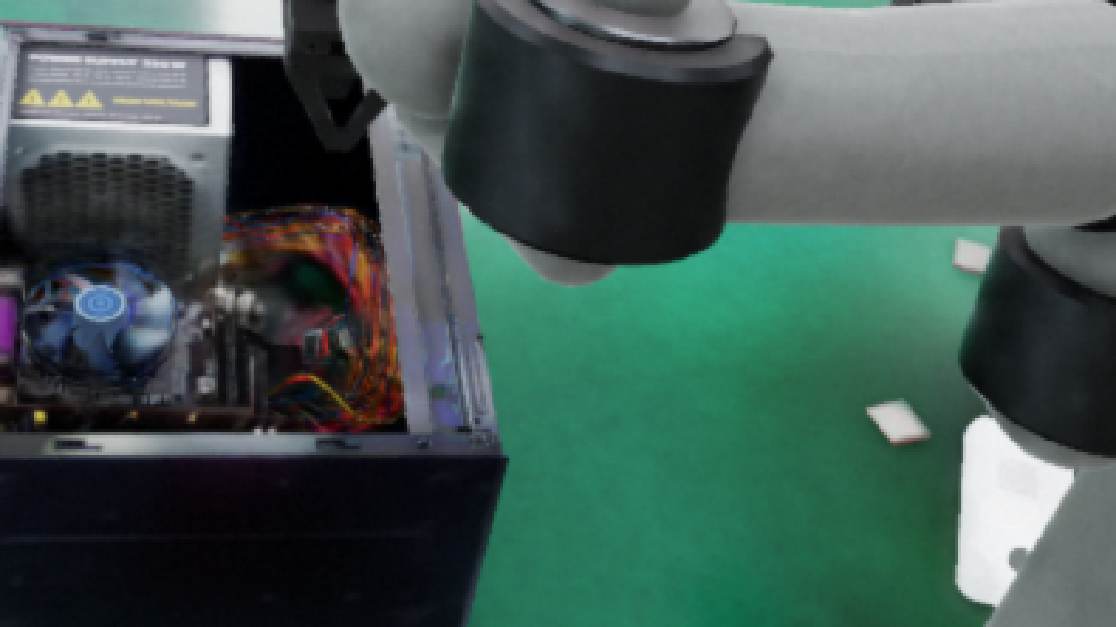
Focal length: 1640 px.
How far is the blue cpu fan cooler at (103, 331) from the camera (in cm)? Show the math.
True size ≈ 9.3 cm
Edges: (20, 331), (177, 331)
Size in pixels = 177 − 20 = 157 px
Distance = focal length × true size ÷ size in pixels = 1640 × 9.3 ÷ 157 = 97.1 cm
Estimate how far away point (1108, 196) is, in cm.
53.9
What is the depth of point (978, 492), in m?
1.09
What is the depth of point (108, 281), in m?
1.07
